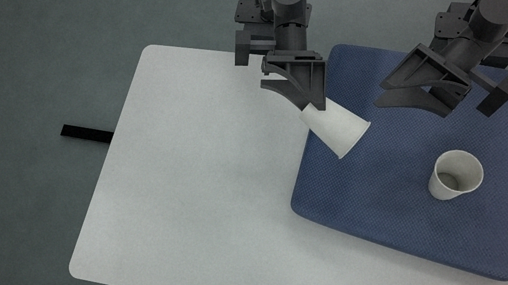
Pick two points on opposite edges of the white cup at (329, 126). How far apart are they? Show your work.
True span ≈ 6.3 cm
Opposite edges: (319, 137), (346, 109)
Apparent span = √((346 - 319)² + (137 - 109)²) = 39 px
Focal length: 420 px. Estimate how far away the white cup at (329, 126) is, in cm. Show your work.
Depth = focal length · true span / apparent span = 420 · 6.3 / 39 = 67.8 cm
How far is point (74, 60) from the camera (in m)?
2.10
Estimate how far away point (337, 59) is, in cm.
96.0
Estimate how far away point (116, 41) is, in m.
2.08
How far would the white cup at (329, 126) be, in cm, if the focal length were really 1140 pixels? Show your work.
Depth = focal length · true span / apparent span = 1140 · 6.3 / 39 = 184.2 cm
